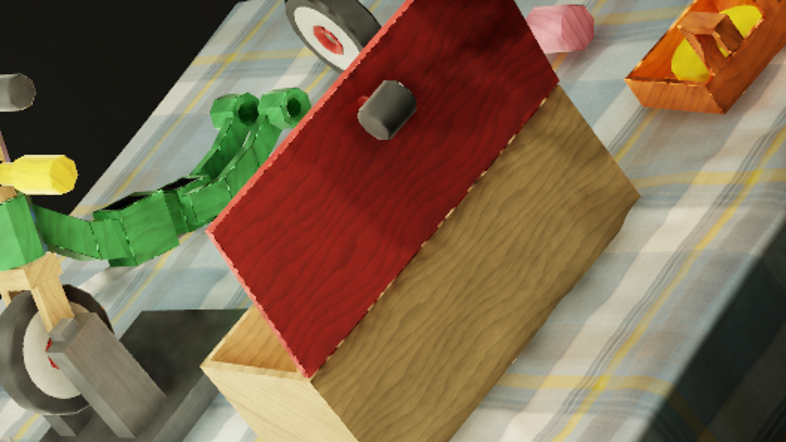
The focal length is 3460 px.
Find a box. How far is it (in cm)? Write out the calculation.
Location: (356, 218)
Endpoints: (250, 426), (555, 74)
Size in the image = √((555 − 250)² + (426 − 74)²) = 466 px
Real size ≈ 18.4 cm
Distance = focal length × real size / size in the image = 3460 × 18.4 / 466 = 136.6 cm
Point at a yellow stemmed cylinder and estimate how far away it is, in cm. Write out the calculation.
Location: (63, 180)
Endpoints: (34, 154), (34, 193)
Size in the image = 193 − 154 = 39 px
Real size ≈ 1.6 cm
Distance = focal length × real size / size in the image = 3460 × 1.6 / 39 = 141.9 cm
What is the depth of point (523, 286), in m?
1.37
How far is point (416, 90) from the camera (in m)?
1.32
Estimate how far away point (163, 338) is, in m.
1.54
